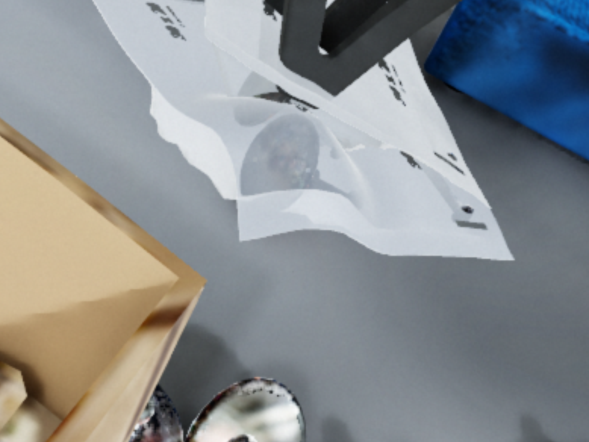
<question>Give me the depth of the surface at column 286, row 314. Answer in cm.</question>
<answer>22.9 cm</answer>
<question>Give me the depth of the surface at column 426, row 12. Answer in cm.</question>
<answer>24.0 cm</answer>
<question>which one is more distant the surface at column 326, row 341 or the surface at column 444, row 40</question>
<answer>The surface at column 444, row 40</answer>
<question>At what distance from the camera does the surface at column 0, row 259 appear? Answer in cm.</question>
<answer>13.8 cm</answer>
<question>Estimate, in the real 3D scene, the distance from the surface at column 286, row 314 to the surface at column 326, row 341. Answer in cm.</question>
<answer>1.2 cm</answer>
